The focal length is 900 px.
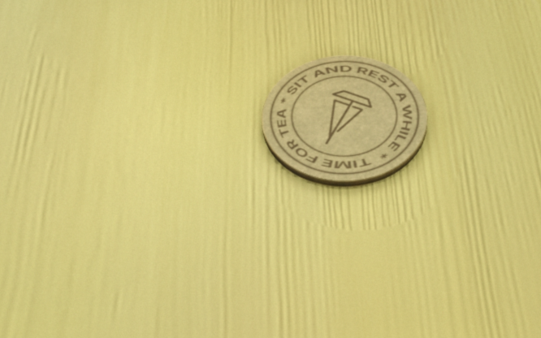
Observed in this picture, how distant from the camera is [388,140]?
1.692 ft

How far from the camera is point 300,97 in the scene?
54.1 cm

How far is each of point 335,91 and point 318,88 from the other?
0.034 feet

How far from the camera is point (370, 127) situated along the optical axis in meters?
0.522

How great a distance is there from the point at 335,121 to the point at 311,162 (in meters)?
0.033

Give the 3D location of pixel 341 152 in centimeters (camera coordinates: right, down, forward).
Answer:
(4.1, -1.0, 51.3)

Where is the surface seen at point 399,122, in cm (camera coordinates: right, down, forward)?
(7.5, -2.7, 52.3)

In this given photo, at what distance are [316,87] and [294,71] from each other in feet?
0.062

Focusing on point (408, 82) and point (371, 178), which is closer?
point (371, 178)

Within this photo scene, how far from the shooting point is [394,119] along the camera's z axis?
52.5 cm

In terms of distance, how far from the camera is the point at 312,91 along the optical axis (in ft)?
1.781

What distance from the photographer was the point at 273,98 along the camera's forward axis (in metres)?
0.542

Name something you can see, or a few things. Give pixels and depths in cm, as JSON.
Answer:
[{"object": "round coaster", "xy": [361, 140], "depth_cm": 51.7}]

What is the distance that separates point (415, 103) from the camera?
531 millimetres

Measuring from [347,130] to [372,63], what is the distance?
0.182ft

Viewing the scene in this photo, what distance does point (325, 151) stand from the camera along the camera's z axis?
514mm

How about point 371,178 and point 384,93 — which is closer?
point 371,178
